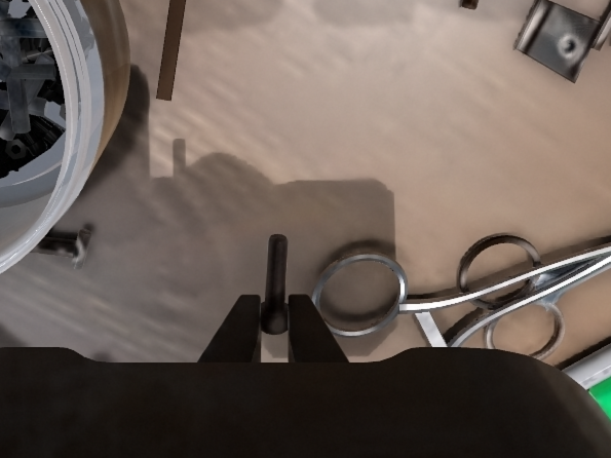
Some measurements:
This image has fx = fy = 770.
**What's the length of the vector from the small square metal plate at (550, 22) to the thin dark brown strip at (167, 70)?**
12.2 centimeters

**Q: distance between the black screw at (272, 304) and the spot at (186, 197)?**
11.4 centimeters

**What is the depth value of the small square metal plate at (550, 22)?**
24.3 centimeters

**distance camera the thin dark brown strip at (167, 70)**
23.9 centimeters

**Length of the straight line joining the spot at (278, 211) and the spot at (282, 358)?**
5.8 centimeters

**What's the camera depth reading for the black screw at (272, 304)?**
15.1 centimeters

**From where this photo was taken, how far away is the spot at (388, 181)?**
26.1 centimeters

